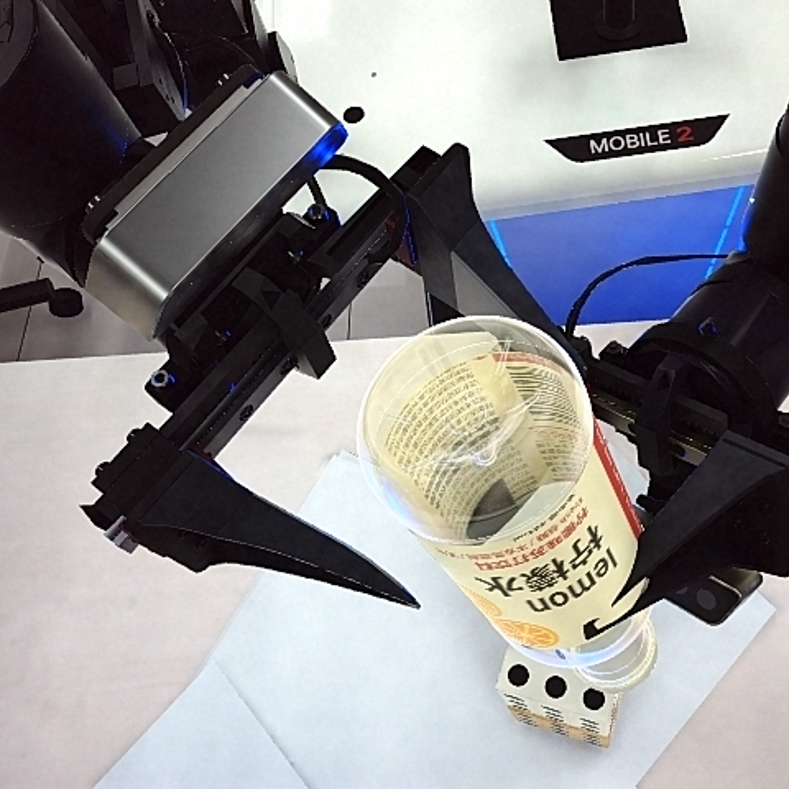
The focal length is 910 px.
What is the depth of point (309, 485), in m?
0.633
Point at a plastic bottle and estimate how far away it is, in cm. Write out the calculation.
Position in the image: (464, 411)
Edges: (424, 546), (616, 467)
Size in the image = √((616 - 424)² + (546 - 467)²) = 208 px
Real size ≈ 6.0 cm
Distance = focal length × real size / size in the image = 910 × 6.0 / 208 = 26.2 cm
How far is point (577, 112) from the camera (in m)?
0.750
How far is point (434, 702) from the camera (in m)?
0.558
